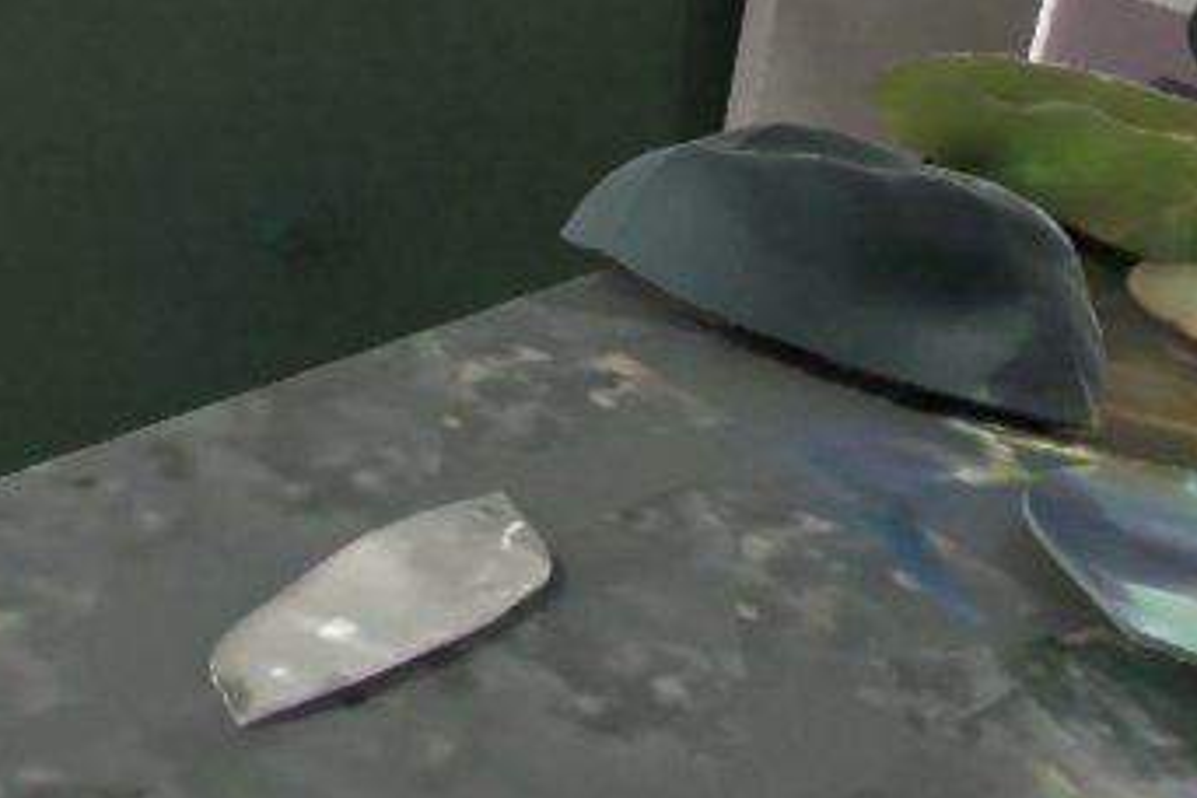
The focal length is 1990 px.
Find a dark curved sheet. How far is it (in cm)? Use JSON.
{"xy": [971, 274], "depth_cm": 47.7}
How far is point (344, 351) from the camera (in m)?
0.844
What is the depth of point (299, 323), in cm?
81.8
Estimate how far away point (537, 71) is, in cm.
83.6
